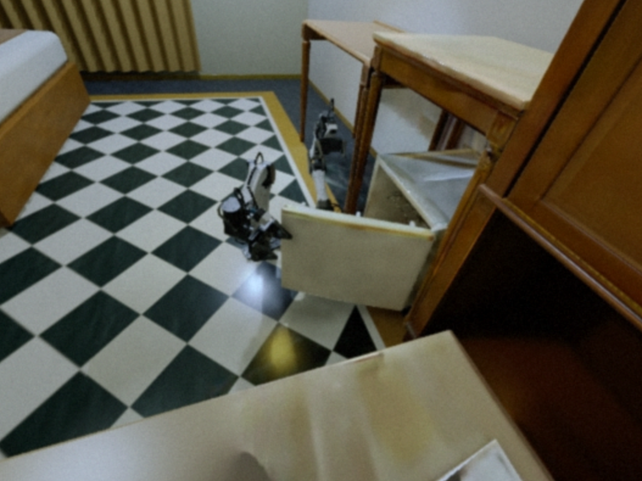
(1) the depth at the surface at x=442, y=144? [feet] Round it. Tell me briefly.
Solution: Roughly 5 ft.
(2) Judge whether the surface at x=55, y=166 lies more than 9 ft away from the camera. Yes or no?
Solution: No
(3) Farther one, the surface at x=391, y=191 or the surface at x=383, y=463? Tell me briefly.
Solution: the surface at x=391, y=191
